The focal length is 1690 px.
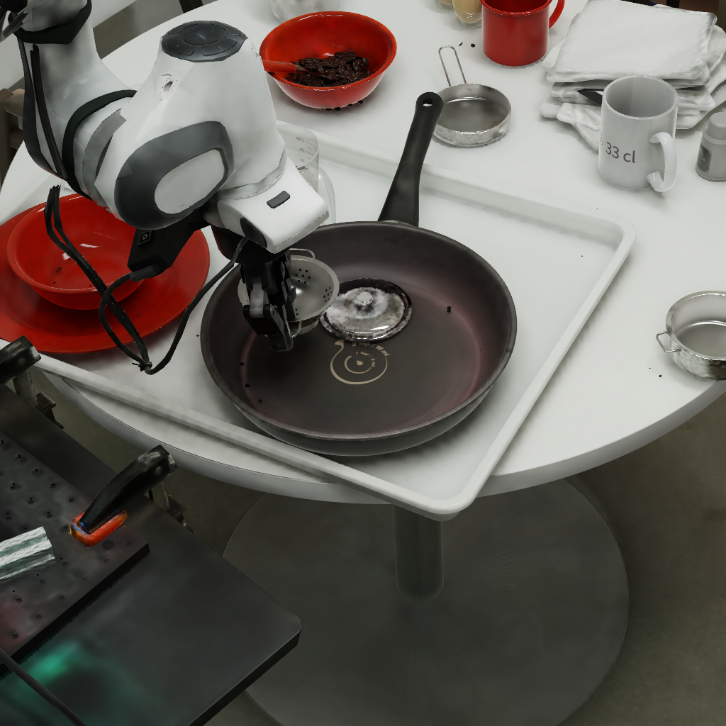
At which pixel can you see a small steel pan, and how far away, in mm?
(479, 120), 1986 mm

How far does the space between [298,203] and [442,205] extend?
17.53 inches

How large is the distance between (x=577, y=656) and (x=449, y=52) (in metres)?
0.825

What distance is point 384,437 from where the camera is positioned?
1551mm

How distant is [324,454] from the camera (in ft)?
5.308

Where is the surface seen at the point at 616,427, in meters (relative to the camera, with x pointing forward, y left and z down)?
(1.629, -0.244, 0.062)

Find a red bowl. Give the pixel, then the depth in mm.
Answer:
(360,31), 2060 mm

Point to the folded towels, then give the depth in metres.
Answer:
(600,54), 1.960 metres

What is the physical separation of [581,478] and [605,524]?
0.103 metres

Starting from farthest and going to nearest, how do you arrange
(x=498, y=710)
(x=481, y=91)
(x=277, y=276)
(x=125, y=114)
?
(x=498, y=710), (x=481, y=91), (x=277, y=276), (x=125, y=114)

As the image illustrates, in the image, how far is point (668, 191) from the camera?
1879 mm

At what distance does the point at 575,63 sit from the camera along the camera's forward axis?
1957mm

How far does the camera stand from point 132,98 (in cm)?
137.8

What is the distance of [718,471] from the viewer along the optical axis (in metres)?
2.527

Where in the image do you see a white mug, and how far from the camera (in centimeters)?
[628, 145], 184.0 centimeters

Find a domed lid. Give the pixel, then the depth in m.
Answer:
(366, 300), 1.731 m

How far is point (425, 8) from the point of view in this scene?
7.098 ft

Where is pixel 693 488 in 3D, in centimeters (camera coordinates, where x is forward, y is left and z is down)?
(250.7, -48.8, 18.5)

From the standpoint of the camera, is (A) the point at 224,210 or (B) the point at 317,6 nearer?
(A) the point at 224,210

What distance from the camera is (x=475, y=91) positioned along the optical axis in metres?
2.011

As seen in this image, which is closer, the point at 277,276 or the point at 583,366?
the point at 277,276

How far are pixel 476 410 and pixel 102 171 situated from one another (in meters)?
0.469
